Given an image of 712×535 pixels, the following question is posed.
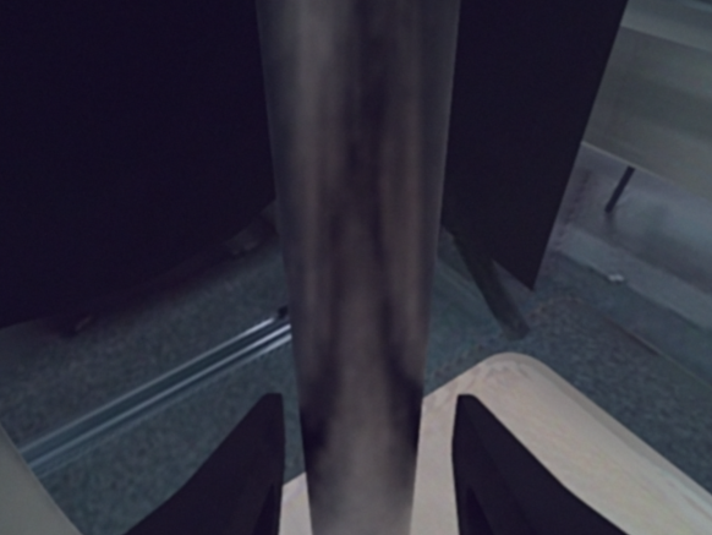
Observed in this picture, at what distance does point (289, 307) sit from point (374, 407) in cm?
1.6

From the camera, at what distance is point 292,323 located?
0.07m

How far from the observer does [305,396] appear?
0.08 metres

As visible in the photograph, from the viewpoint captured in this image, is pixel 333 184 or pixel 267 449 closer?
pixel 333 184

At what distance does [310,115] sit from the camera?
5.1 cm

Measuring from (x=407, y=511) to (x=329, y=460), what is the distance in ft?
0.07

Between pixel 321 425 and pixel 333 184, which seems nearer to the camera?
pixel 333 184

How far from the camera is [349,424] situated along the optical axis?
7.5 cm

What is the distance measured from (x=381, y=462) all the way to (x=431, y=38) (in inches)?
2.16

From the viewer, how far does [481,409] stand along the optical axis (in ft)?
0.32

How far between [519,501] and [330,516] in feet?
0.10

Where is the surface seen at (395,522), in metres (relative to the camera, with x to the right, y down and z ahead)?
(0.006, 0.039, 0.093)

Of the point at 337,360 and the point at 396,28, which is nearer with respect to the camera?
the point at 396,28

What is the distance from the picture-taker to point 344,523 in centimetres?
9.1

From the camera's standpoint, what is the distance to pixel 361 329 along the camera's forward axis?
65 millimetres

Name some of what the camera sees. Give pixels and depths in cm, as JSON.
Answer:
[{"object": "pole stand", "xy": [361, 159], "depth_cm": 5.2}]

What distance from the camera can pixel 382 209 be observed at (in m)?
0.06

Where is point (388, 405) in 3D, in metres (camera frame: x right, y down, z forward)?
(0.004, 0.017, 0.074)
